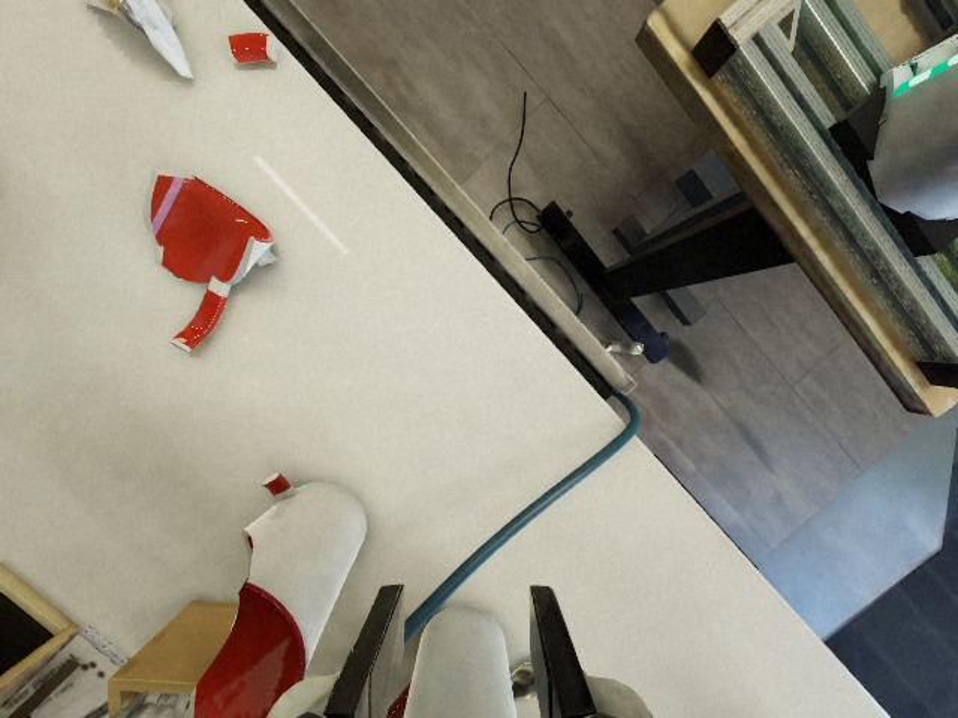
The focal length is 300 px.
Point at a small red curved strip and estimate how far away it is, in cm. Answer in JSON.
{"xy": [207, 325], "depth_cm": 23.6}
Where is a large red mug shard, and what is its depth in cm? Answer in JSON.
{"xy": [223, 241], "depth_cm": 23.4}
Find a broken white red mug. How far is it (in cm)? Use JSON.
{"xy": [265, 657], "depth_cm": 18.6}
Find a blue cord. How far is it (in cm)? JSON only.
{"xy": [481, 558], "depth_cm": 19.0}
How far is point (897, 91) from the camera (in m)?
0.29
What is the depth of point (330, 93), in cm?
28.4
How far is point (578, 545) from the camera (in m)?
0.27
